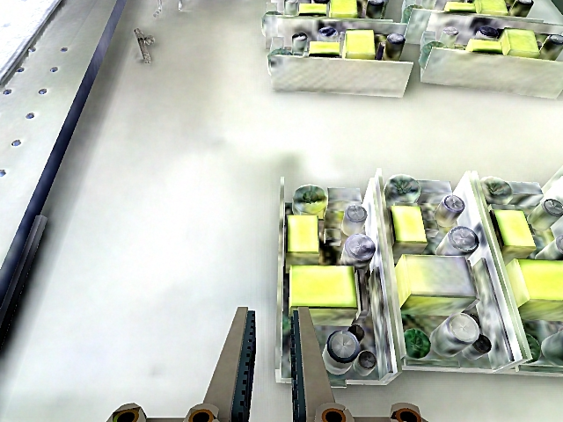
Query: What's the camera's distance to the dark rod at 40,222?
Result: 22.0 cm
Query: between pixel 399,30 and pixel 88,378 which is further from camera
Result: Pixel 399,30
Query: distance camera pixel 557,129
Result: 26.9 cm
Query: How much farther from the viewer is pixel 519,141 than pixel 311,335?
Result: 12.7 cm
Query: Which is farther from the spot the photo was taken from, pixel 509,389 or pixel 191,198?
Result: Pixel 191,198
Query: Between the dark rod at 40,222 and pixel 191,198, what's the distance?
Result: 8.6 cm
